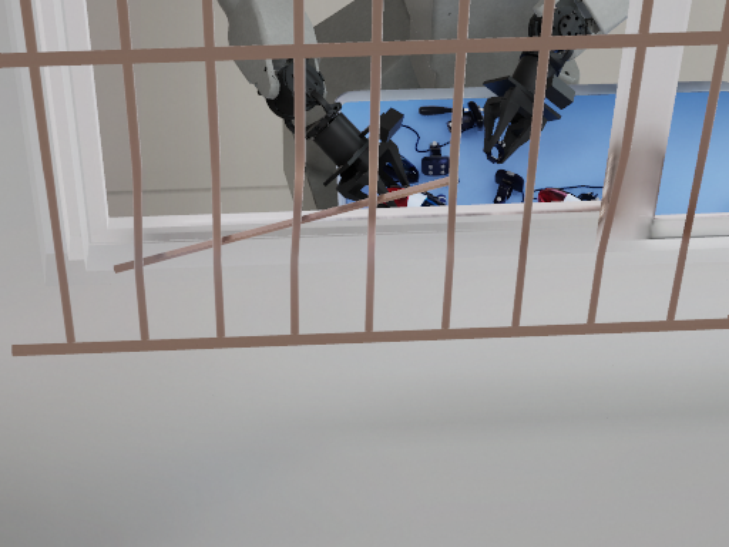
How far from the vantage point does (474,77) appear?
3.841 m

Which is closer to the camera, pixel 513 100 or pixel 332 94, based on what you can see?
pixel 513 100

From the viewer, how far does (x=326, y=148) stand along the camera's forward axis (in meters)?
3.397

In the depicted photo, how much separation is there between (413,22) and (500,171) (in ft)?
1.452

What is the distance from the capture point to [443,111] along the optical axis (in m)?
3.609

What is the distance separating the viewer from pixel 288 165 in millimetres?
4374

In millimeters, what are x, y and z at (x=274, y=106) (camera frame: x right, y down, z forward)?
(-125, -231, 3398)

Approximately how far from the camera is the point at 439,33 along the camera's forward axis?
147.20 inches

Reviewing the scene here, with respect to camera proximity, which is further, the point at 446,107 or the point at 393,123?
the point at 446,107

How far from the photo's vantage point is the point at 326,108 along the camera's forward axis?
3371mm

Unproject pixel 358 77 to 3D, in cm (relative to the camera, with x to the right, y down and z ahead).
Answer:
(-1.1, -32.8, 411.4)

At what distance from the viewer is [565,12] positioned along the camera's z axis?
137.71 inches

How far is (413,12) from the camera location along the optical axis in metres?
3.840

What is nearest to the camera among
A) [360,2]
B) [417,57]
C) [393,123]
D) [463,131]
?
[393,123]

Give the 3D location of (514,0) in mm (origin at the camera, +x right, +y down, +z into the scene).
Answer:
(228, -414, 3726)

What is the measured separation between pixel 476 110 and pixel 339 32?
664mm

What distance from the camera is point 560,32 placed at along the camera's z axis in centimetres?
348.1

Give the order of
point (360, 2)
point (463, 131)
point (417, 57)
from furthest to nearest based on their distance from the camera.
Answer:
point (360, 2), point (417, 57), point (463, 131)

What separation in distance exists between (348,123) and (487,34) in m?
0.457

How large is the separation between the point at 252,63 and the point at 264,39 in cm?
4.0

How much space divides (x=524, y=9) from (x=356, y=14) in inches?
19.78

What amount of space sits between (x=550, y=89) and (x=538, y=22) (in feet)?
0.530
